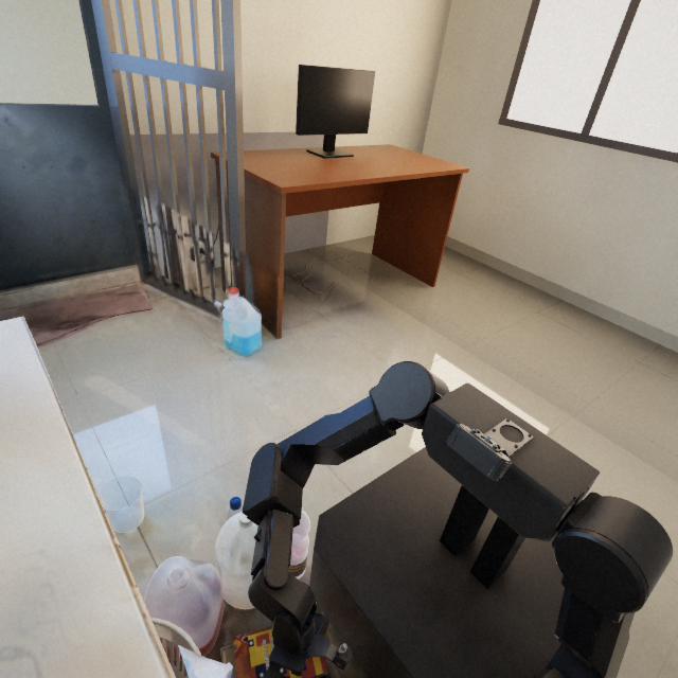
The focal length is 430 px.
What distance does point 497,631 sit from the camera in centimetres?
91.6

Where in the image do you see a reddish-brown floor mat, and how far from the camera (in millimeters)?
[103,307], 2241 millimeters

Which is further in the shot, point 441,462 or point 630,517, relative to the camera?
point 441,462

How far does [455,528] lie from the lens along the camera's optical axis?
3.330 feet

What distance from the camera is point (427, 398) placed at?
2.647 ft

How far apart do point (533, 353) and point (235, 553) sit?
73.28 inches

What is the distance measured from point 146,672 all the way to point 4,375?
523mm

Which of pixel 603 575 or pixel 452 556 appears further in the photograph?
pixel 452 556

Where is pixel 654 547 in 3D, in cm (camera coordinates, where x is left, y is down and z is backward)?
(-43.0, 28.4, -59.1)

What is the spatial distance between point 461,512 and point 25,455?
838 mm

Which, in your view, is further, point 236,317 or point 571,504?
point 236,317

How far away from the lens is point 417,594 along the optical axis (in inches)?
37.91

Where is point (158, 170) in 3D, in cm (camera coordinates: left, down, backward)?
(82.6, -77.3, -198.1)

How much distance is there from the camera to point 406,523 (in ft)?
3.630

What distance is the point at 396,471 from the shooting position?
124.2cm

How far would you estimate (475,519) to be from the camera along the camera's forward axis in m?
0.981

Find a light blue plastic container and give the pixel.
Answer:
(248, 332)

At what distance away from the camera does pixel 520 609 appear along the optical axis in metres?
0.958

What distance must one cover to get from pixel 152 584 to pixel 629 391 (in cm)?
217.8

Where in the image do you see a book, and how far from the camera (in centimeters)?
(239,641), 101.2 centimeters
